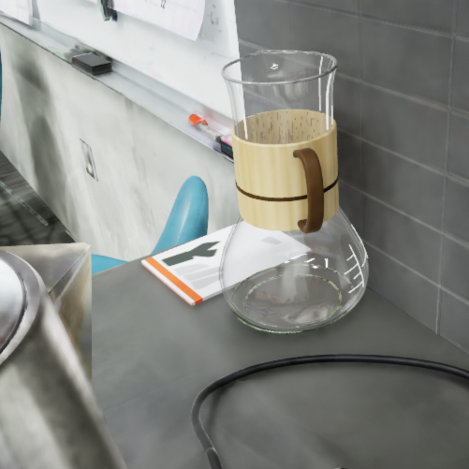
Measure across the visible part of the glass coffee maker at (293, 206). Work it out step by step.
Actual span ≈ 22.8 cm
Edge pixels: (293, 50), (293, 333)
Apparent span = 333 - 50 = 283 px
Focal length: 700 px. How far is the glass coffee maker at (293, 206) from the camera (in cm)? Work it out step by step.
Distance from the camera = focal length · actual span / apparent span = 700 · 22.8 / 283 = 56.4 cm
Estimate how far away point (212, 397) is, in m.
0.534
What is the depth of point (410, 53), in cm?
49.3
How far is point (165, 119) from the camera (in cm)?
121.3
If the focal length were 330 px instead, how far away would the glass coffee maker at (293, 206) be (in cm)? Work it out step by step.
Distance from the camera = focal length · actual span / apparent span = 330 · 22.8 / 283 = 26.6 cm
